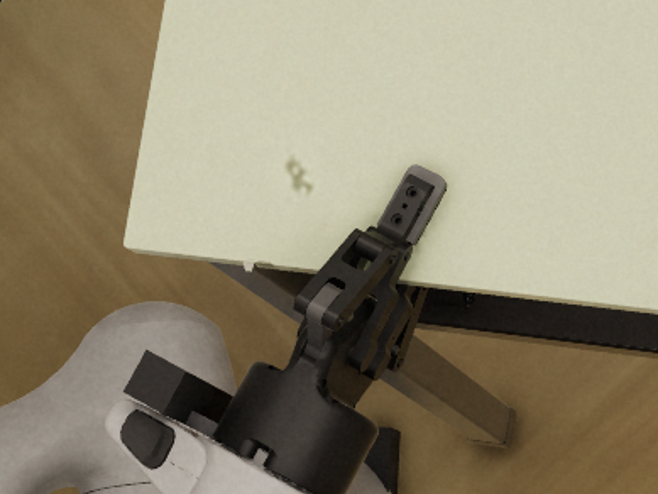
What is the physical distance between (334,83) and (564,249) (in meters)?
0.154

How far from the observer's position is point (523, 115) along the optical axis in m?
1.507

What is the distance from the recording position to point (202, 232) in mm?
1547

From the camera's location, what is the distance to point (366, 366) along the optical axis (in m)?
1.500

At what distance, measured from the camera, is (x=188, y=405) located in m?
1.513

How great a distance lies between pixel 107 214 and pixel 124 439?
35.44 inches

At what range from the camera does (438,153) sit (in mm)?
1517

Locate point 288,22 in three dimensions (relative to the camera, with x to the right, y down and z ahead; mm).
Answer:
(-22, -119, 1555)

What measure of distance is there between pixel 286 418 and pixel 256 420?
1.6 cm

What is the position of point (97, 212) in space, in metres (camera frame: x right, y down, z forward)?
(-0.190, -0.028, 2.395)

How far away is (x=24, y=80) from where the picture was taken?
7.993 feet

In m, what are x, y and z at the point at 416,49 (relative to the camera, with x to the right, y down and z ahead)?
(0.046, -0.102, 1.531)

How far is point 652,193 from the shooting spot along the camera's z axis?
58.26 inches

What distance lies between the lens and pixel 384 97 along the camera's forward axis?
1.531 m

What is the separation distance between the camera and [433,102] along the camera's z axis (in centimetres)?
152.3
